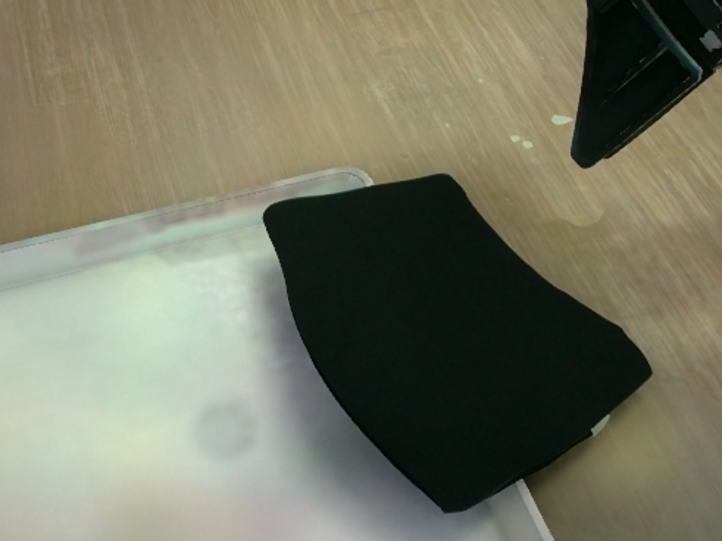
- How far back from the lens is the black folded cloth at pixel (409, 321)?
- 19.1 inches
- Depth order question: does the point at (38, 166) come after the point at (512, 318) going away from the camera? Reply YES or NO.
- YES
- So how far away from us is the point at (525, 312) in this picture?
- 20.0 inches
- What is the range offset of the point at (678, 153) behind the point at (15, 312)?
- 5.0 inches
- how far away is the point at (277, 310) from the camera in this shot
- 21.0 inches
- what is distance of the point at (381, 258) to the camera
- 20.2 inches
